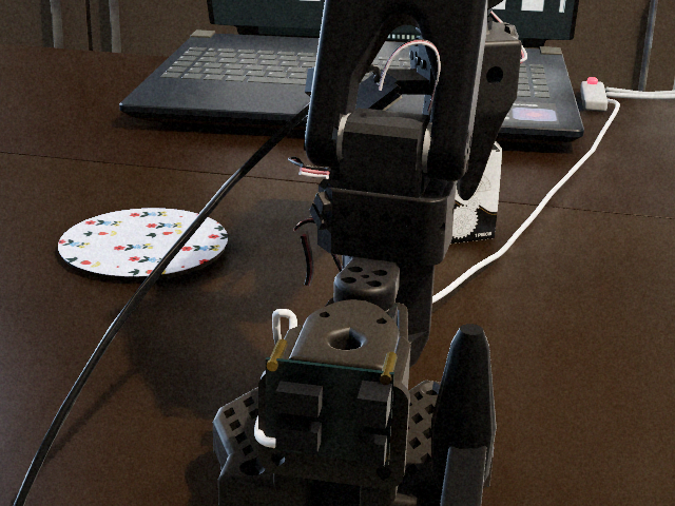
Tell me the distance from the viewpoint to the white cable at (x=507, y=245).
664 millimetres.
Which has the larger depth value, the hub at (x=598, y=99) or the point at (x=207, y=333)?
The hub at (x=598, y=99).
Does the point at (x=578, y=233) appear closer to the camera than the point at (x=306, y=253) in this picture?
No.
The point at (x=300, y=40) closer than the point at (x=345, y=434)?
No.
Is the distance from the camera to the point at (x=586, y=372) smaller than the distance from the camera to the point at (x=389, y=153)?
No.
